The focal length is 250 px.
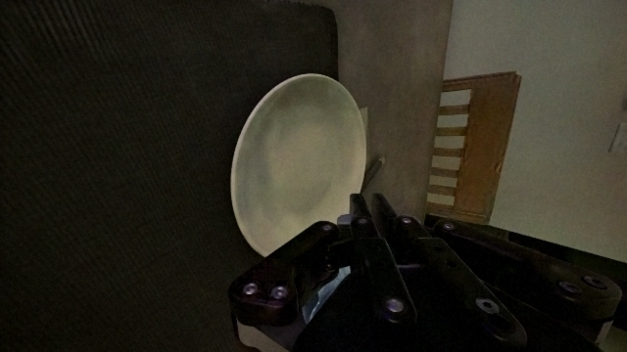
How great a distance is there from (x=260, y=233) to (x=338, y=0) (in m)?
0.267

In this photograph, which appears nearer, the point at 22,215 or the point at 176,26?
the point at 22,215

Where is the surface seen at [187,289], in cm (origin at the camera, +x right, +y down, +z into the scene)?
(-10.7, 9.7, 20.9)

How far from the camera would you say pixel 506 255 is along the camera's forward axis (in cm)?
9.7

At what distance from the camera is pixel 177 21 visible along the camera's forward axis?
16.5 cm

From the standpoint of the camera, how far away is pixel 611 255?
1.058 m

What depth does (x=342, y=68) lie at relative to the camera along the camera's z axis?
12.00 inches

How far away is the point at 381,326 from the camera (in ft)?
0.216

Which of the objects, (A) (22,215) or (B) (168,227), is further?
(B) (168,227)

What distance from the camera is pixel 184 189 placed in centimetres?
19.0

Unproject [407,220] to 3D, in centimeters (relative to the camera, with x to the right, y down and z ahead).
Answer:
(4.7, 2.2, 12.3)

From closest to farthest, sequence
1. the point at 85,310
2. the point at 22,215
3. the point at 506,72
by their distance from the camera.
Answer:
the point at 22,215 < the point at 85,310 < the point at 506,72

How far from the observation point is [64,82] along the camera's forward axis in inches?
5.20

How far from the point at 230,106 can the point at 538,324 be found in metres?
0.214

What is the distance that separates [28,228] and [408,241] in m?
0.198

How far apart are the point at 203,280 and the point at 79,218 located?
0.106m

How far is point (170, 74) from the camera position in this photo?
0.168 metres

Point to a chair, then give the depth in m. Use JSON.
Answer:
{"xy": [493, 138], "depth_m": 0.652}
